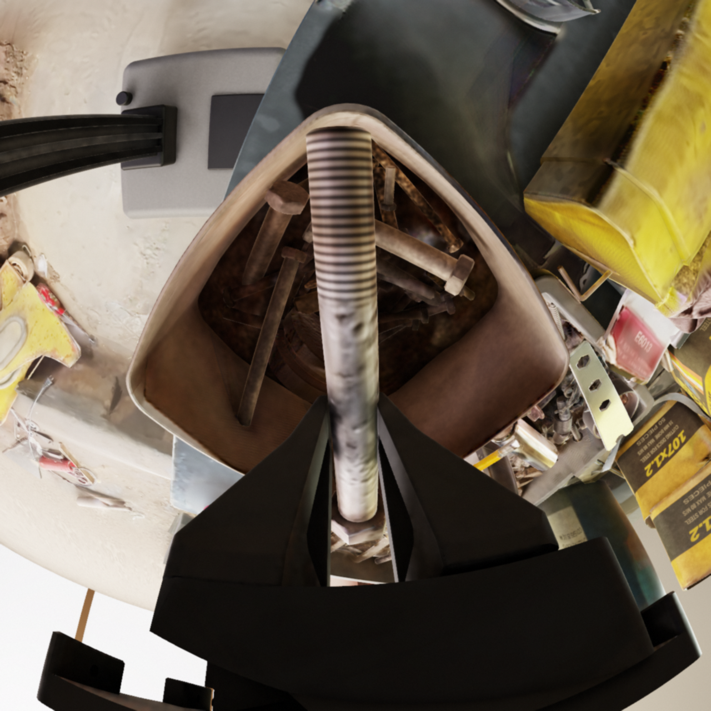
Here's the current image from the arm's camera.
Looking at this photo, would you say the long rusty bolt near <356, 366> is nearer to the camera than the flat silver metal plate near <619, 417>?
Yep
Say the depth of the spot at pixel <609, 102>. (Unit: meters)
0.101
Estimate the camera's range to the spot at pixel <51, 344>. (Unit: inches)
41.0
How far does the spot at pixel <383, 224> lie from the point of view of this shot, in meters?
0.147
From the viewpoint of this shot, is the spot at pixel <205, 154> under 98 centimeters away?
Yep
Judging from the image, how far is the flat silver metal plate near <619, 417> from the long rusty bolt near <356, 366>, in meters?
0.278
